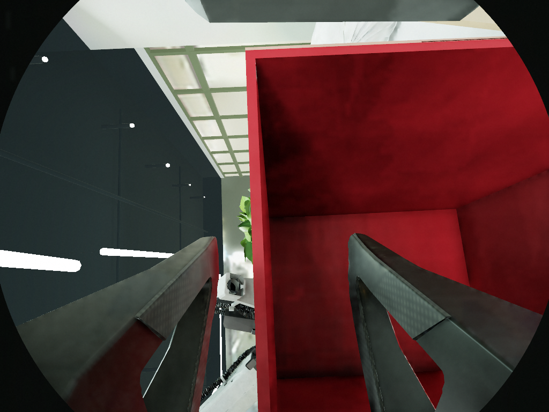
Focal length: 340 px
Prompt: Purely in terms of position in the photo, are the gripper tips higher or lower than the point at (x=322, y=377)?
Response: higher

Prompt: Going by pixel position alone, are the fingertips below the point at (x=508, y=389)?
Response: no

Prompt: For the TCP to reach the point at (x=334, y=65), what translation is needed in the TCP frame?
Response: right: 0.017 m, up: 0.054 m, forward: 0.026 m

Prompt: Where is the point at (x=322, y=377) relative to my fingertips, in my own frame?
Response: right: 0.041 m, down: 0.224 m, forward: 0.104 m

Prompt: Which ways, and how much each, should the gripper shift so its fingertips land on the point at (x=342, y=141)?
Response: right: 0.031 m, up: 0.013 m, forward: 0.071 m

